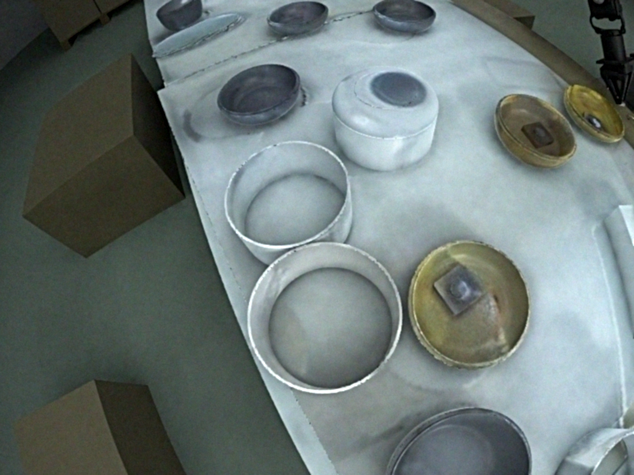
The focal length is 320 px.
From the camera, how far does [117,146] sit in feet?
2.098

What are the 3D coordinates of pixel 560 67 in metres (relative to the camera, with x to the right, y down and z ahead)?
(0.551, -0.385, 0.495)

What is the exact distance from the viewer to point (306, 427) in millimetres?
294

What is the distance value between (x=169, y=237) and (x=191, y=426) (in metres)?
0.522

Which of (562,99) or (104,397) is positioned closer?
(562,99)

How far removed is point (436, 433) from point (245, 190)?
0.362 metres

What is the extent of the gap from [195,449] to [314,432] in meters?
0.503

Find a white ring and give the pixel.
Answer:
[307,256]

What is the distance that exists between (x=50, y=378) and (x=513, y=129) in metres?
1.350

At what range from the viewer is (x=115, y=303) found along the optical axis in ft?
2.561

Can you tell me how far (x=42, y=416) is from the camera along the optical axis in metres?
0.456

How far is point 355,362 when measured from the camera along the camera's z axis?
31.5 centimetres

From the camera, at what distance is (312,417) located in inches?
11.58

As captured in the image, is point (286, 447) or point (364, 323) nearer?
point (364, 323)

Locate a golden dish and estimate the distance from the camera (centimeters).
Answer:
[461, 309], 31.1 centimeters

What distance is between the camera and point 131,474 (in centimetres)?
41.1

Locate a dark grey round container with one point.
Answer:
(395, 13)

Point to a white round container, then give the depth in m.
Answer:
(388, 156), 0.386 m

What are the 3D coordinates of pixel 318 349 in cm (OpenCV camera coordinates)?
(0.1, 12.0, 32.6)

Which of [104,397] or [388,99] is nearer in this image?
[388,99]

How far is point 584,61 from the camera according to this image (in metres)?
1.019
